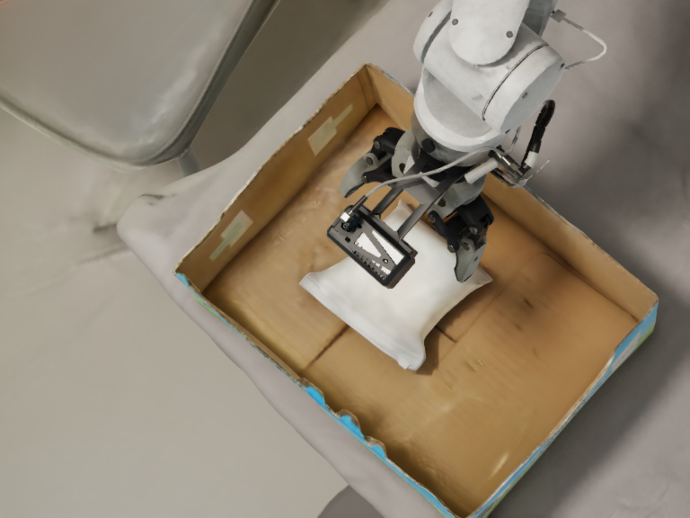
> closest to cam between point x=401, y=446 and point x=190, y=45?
Point x=401, y=446
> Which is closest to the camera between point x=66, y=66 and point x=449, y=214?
Point x=449, y=214
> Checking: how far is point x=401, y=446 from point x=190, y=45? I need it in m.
Roughly 0.64 metres
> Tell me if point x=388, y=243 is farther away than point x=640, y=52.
No
